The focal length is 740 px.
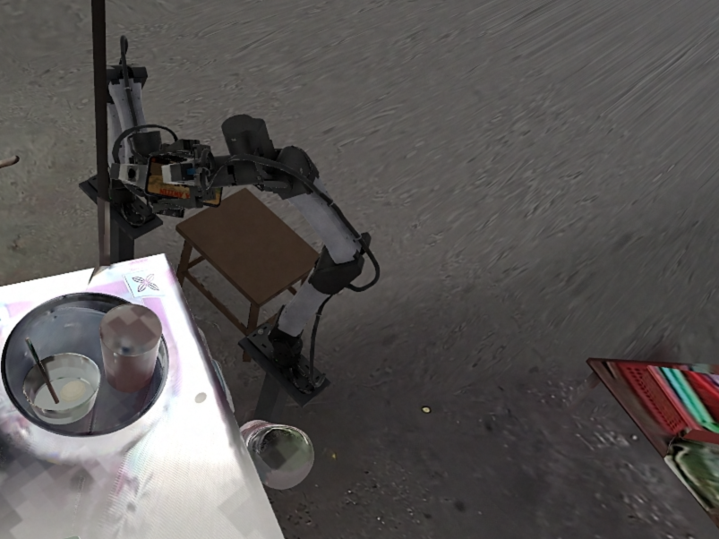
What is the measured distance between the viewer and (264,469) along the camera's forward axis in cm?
127.8

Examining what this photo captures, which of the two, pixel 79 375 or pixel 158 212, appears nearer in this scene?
pixel 79 375

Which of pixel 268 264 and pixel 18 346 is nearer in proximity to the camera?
pixel 18 346

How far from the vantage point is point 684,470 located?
2019 millimetres

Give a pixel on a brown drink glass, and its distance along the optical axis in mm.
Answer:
(131, 334), 1200 mm

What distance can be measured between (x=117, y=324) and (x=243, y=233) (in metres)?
0.920

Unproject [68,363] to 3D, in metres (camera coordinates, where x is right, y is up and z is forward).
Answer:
(-0.488, -0.158, 1.255)

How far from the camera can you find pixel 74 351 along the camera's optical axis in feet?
4.308

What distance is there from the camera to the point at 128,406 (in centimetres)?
127.9

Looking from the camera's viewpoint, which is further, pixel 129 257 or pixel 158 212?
pixel 129 257

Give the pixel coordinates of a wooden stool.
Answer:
[226,241]

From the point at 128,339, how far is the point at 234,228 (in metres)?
0.939

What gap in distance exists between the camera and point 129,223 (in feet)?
6.268

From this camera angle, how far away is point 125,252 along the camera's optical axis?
6.818 feet

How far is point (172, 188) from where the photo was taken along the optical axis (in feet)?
4.571

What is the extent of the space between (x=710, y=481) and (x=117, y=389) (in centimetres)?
160.4

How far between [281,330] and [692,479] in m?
1.219

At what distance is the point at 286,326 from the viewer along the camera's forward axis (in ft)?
5.360

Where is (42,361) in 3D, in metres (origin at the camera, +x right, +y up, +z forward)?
(-0.516, -0.149, 1.221)
